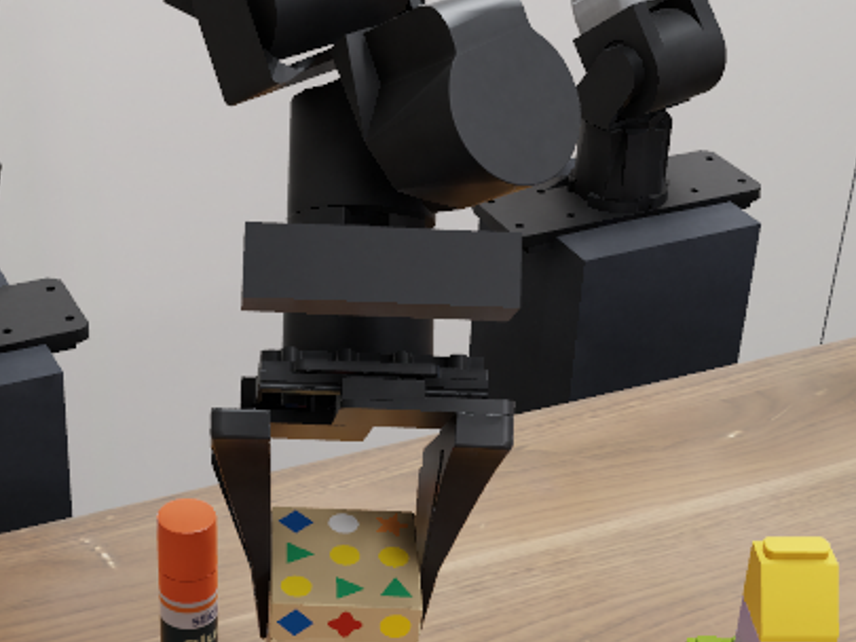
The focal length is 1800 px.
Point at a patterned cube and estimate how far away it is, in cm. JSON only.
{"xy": [328, 556], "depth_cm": 68.4}
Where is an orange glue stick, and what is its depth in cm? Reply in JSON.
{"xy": [180, 609], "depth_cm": 78.3}
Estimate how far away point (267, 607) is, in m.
0.69
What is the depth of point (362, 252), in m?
0.58
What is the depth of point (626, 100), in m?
1.17
